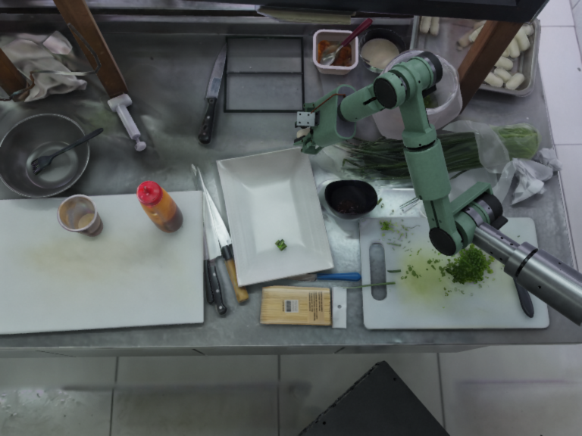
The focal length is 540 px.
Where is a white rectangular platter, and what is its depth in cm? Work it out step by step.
Pixel: (260, 185)
Edges: (264, 152), (286, 277)
Size in the image = sqrt((286 - 264)^2 + (277 - 152)^2) = 127 px
True size ≈ 29.7 cm
Depth = focal length * true size / size in the image = 540 * 29.7 / 127 = 126.3 cm
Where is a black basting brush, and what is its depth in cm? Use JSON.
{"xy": [38, 166], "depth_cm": 124.3}
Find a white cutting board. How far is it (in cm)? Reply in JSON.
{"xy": [424, 281], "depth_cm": 119.9}
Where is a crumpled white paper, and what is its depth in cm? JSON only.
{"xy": [533, 181], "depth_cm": 122.0}
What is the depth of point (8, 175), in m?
1.213
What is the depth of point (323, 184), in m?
1.270
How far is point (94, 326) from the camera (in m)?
1.142
